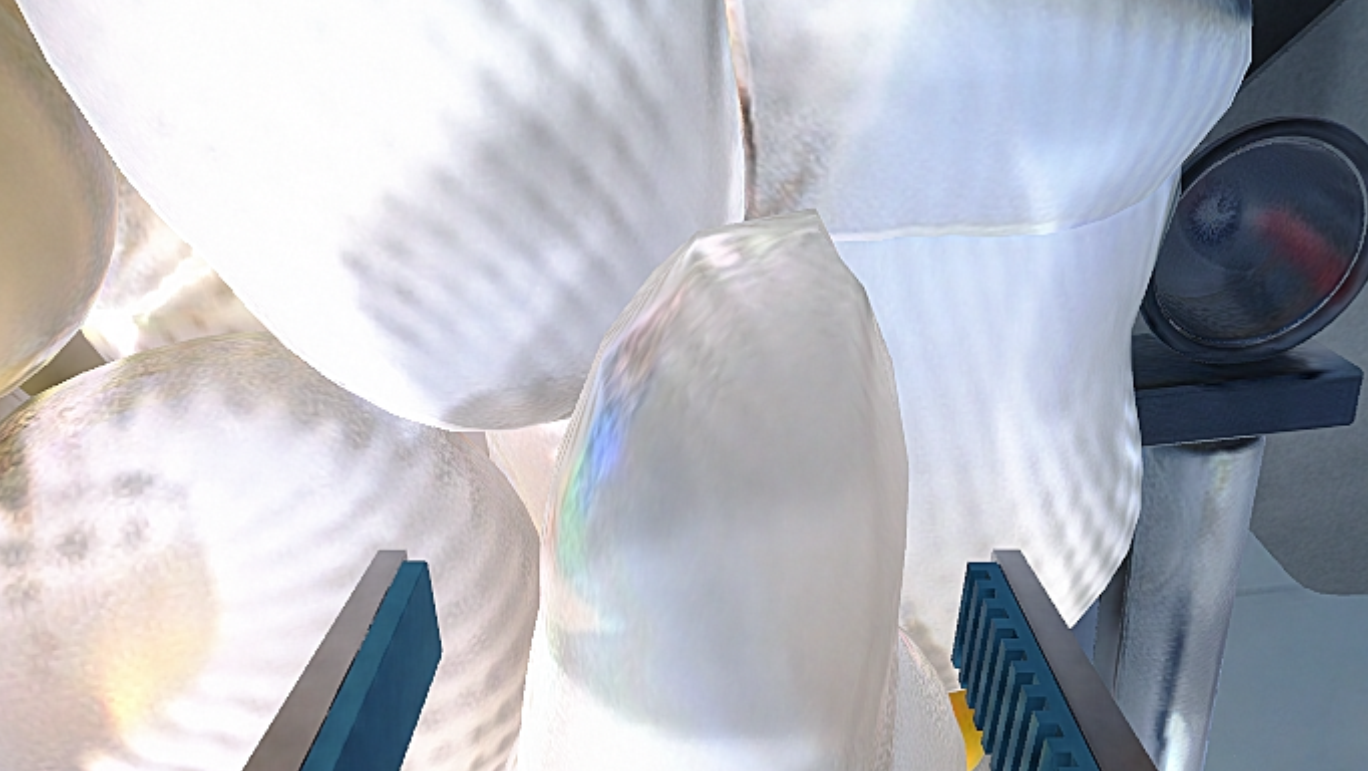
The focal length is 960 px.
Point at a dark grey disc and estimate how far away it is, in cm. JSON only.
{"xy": [1244, 185], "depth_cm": 35.5}
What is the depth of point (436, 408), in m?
0.150
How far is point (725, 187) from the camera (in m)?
0.143
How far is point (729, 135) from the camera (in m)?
0.139
